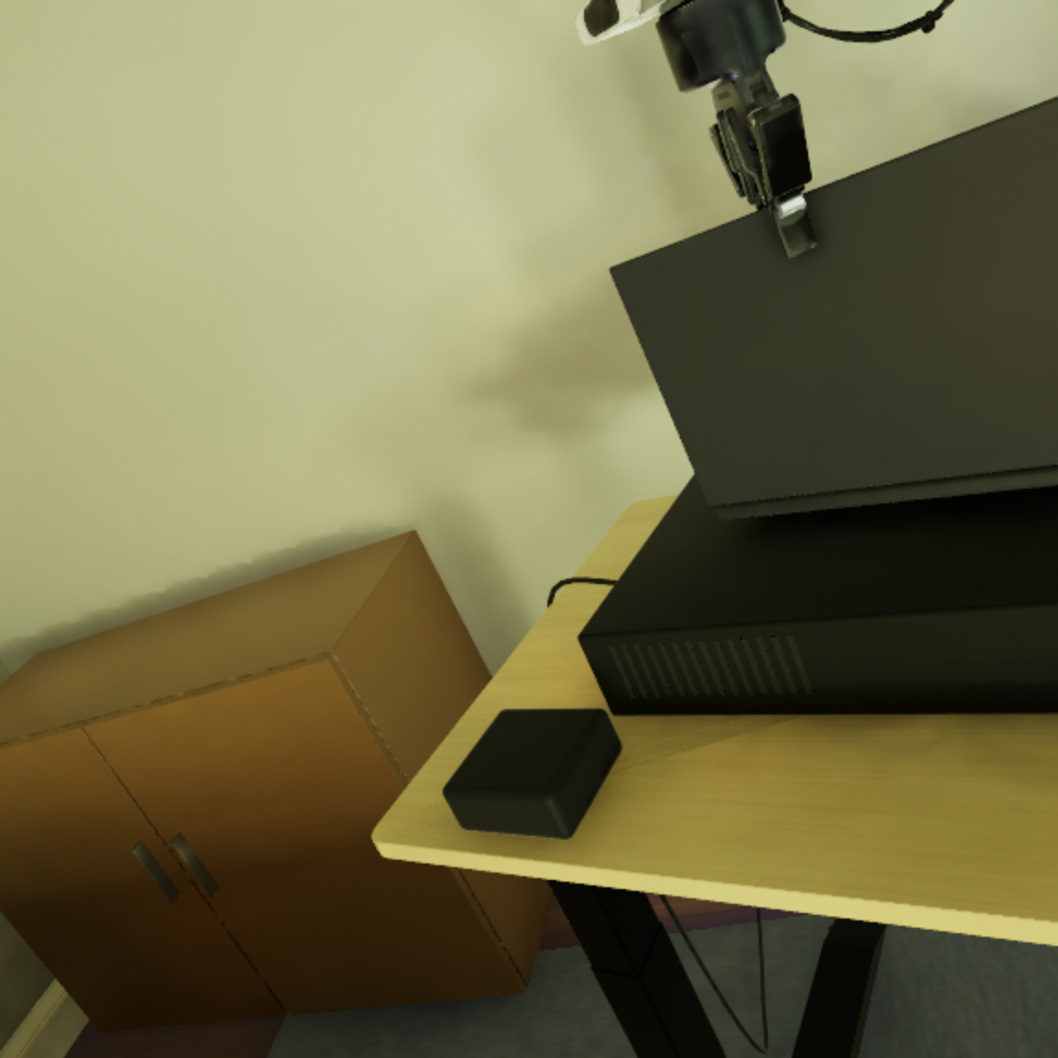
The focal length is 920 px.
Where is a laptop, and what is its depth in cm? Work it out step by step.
Position in the image: (990, 373)
Edges: (850, 174), (973, 493)
Span in pixels = √((973 - 850)² + (493 - 174)²) = 342 px
Actual span ≈ 24.5 cm
Depth = focal length · actual span / span in pixels = 920 · 24.5 / 342 = 65.9 cm
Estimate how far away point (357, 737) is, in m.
1.504
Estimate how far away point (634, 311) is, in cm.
76.1
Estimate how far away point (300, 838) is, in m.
1.650
